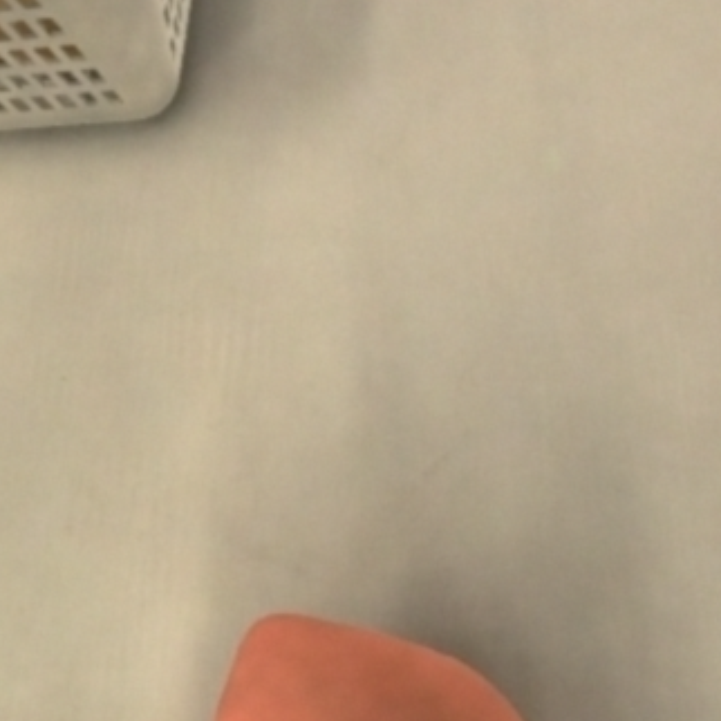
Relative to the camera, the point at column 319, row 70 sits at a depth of three hundred twenty-two millimetres.
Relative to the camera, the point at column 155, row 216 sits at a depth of three hundred millimetres.
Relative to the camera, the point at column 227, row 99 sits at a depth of three hundred twenty-three millimetres.
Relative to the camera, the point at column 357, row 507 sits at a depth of two hundred twenty-nine millimetres.
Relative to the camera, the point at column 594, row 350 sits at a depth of two hundred forty-two millimetres.
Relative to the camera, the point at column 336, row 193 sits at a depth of two hundred ninety-one millimetres.
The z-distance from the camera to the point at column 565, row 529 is two hundred fifteen millimetres.
